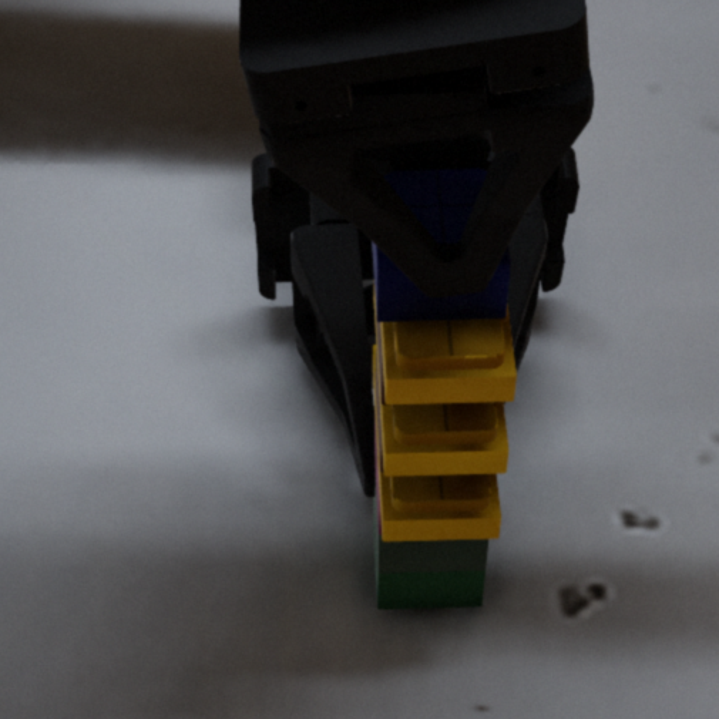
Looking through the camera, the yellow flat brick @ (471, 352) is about 41.5 centimetres away.
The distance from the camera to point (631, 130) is 66.4 centimetres.
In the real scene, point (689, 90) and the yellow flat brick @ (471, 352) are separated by 30.3 centimetres, point to point.
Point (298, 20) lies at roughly 32.6 centimetres from the camera.
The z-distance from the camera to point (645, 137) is 66.1 centimetres.
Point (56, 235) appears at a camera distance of 62.7 centimetres.
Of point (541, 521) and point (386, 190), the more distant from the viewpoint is point (541, 521).
